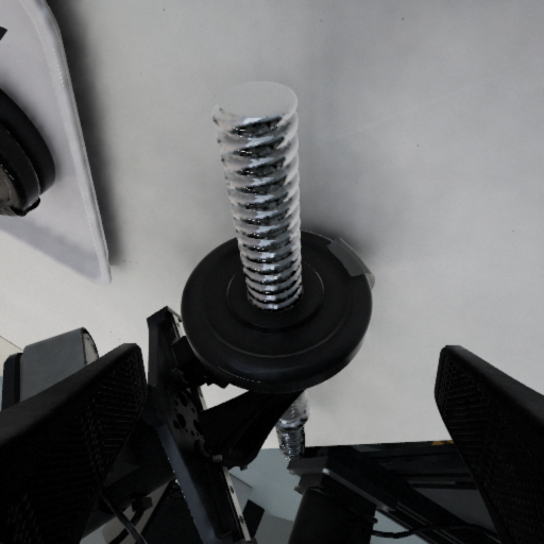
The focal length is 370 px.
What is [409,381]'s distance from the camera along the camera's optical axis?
28.2cm

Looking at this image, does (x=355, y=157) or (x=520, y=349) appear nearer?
(x=355, y=157)

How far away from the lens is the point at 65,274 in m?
0.432

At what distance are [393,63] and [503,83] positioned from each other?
37mm

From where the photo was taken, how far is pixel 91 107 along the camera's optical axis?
21.5 cm

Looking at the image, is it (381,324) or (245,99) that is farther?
(381,324)

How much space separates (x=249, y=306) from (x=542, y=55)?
0.460ft

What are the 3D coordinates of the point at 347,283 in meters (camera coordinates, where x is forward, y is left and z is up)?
(0.183, -0.038, -0.006)

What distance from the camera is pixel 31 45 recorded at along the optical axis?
0.195 metres

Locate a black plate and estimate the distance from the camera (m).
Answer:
(305,357), 0.155 m

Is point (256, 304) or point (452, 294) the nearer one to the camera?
point (256, 304)

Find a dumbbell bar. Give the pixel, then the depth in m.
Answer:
[271,107], 0.106 m

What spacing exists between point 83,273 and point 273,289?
261mm

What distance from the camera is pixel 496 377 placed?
9.6cm

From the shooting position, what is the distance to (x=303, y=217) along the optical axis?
8.11 inches

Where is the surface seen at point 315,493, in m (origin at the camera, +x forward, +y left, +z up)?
(0.490, -0.057, -0.294)

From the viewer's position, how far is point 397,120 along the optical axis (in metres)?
0.147

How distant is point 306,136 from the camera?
16.9cm
